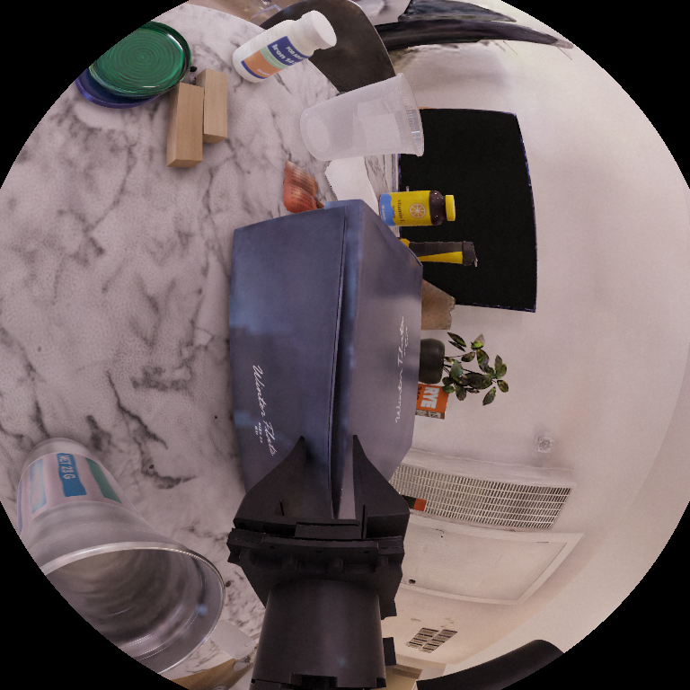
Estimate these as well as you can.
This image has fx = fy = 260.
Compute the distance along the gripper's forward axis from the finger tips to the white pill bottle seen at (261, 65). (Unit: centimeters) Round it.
Around 3 cm to go.
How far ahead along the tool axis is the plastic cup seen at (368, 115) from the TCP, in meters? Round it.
Something like 0.09 m.
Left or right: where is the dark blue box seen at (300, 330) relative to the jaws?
Left, no doubt.
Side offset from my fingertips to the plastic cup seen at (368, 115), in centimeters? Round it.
Probably 4 cm to the right.
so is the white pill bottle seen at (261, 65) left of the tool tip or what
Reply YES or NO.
YES
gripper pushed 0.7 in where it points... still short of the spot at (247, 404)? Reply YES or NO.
YES
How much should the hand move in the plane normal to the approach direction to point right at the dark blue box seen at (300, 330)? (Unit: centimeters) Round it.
Move 2 cm to the left and 8 cm up.
